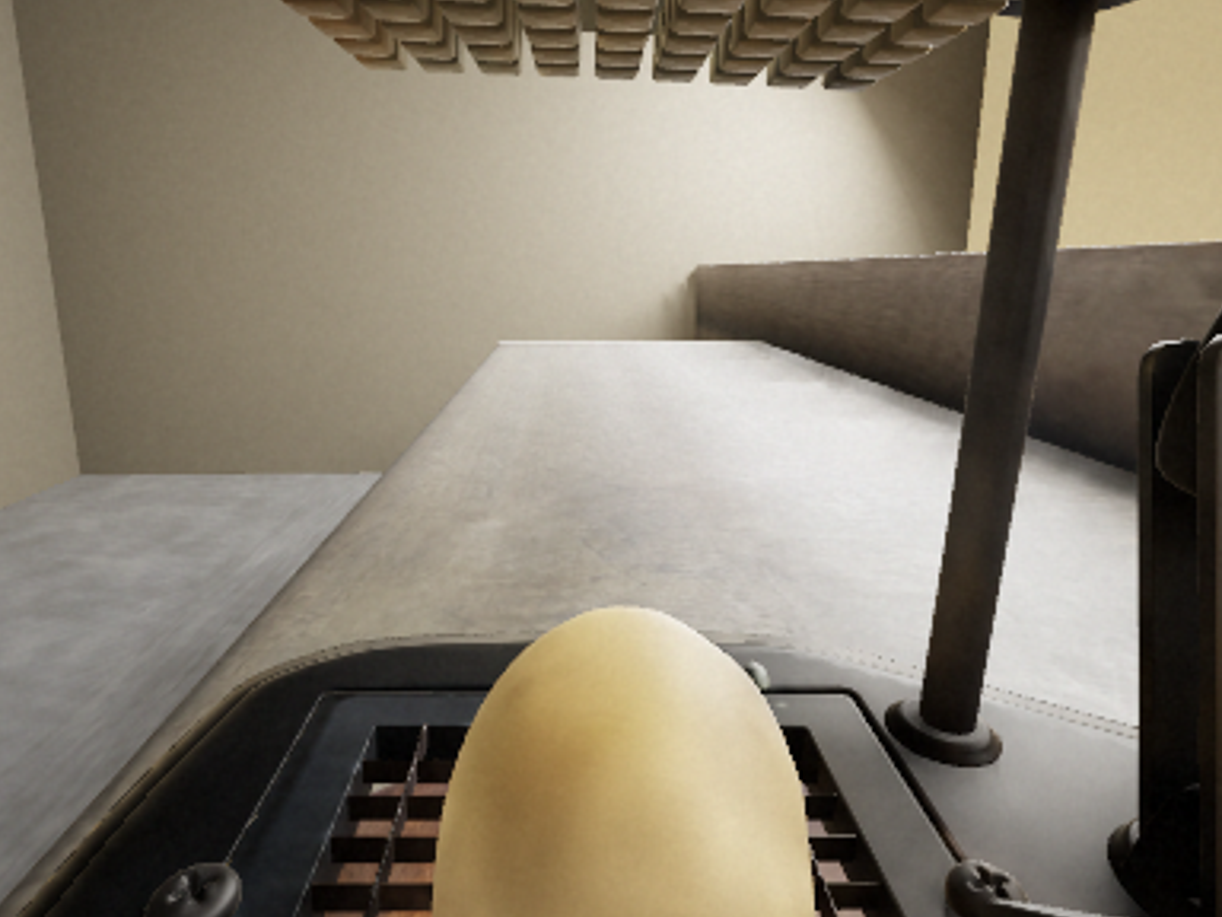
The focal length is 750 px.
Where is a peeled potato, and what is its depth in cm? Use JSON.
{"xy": [599, 870], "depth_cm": 7.3}
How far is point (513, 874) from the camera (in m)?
0.076
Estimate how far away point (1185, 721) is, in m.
0.123
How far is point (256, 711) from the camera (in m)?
0.164
